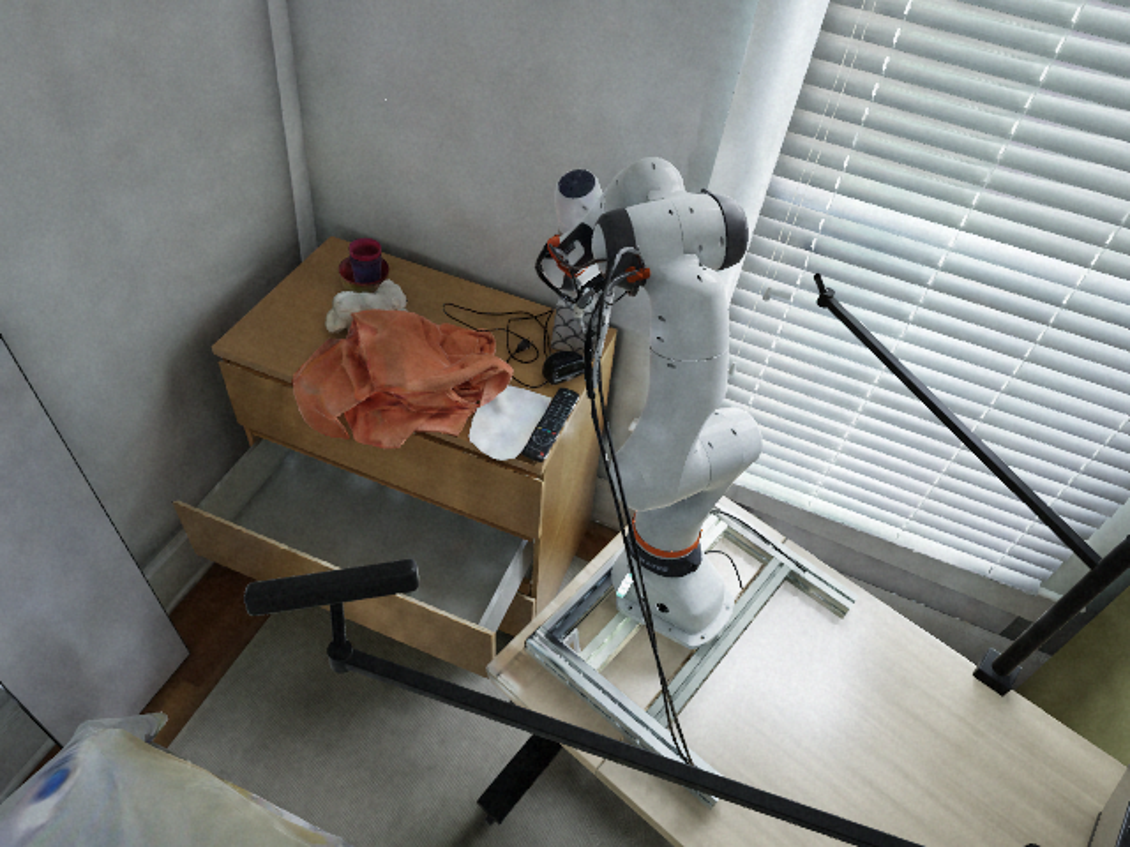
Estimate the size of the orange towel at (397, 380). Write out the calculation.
Actual span ≈ 40.3 cm
Endpoints: (307, 360), (490, 401)
Apparent span = sqrt((490 - 307)^2 + (401 - 360)^2) = 188 px
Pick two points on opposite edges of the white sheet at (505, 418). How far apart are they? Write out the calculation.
Actual span ≈ 12.3 cm
Endpoints: (483, 405), (531, 433)
Apparent span = sqrt((531 - 483)^2 + (433 - 405)^2) = 56 px
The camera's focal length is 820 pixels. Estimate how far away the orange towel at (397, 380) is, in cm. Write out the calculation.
Depth = focal length * actual span / apparent span = 820 * 40.3 / 188 = 175.8 cm
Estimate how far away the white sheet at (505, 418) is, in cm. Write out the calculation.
Depth = focal length * actual span / apparent span = 820 * 12.3 / 56 = 180.1 cm
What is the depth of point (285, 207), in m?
2.031
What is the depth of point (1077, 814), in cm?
132.8
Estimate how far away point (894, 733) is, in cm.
138.8
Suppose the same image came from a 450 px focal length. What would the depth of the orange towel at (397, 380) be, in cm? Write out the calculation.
Depth = focal length * actual span / apparent span = 450 * 40.3 / 188 = 96.5 cm
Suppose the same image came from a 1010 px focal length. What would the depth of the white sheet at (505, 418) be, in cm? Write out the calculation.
Depth = focal length * actual span / apparent span = 1010 * 12.3 / 56 = 221.8 cm
